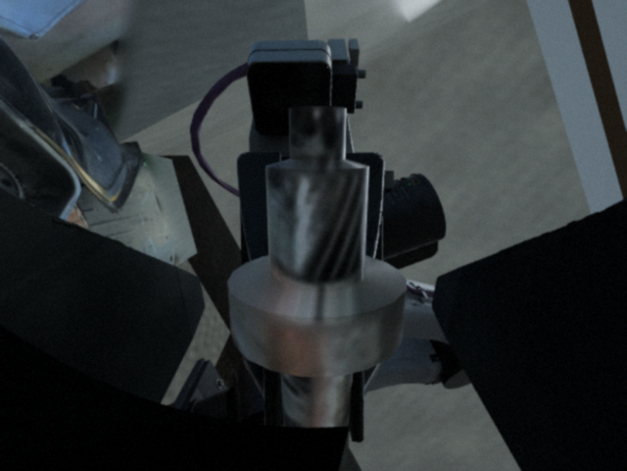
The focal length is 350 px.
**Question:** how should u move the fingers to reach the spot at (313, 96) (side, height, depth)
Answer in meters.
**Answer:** Left by 0.002 m, up by 0.041 m, forward by 0.111 m.

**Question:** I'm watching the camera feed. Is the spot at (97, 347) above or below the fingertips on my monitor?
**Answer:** Below.

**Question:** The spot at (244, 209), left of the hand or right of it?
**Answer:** Left.

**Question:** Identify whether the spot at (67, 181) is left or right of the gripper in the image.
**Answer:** Left.

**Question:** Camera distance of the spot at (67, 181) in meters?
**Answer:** 0.384 m.

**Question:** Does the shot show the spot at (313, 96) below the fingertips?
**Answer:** No.

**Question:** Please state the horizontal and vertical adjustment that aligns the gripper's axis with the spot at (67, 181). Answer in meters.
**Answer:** Left by 0.275 m, down by 0.059 m.

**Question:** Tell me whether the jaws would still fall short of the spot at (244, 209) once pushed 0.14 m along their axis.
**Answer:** No.

